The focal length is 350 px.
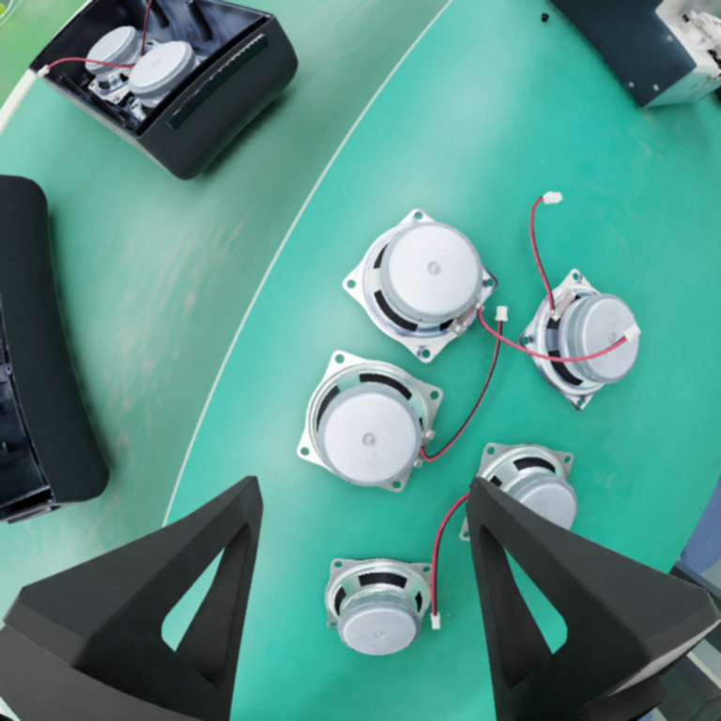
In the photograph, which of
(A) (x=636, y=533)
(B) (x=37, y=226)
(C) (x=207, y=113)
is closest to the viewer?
(C) (x=207, y=113)

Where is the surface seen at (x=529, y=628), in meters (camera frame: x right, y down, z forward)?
(0.044, 0.070, 0.066)

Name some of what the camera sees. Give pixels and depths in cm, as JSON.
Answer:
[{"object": "silver speaker driver", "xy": [366, 398], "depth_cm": 15.0}]

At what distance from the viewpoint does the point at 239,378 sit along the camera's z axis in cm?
18.6

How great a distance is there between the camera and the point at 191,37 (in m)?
0.164

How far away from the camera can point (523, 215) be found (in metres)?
0.180

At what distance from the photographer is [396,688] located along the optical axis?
0.192 metres

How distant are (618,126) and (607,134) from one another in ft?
0.064

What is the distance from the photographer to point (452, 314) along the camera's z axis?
152 millimetres

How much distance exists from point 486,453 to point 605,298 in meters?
0.106

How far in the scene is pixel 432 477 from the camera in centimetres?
18.6

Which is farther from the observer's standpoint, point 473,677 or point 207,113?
point 473,677

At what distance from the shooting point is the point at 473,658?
0.190 meters

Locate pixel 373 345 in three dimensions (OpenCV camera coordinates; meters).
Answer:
(0.007, -0.008, 0.184)

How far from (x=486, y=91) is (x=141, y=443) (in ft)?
1.055

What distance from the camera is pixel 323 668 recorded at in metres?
0.192

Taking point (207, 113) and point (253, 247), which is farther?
point (253, 247)

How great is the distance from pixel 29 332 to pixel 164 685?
0.204m
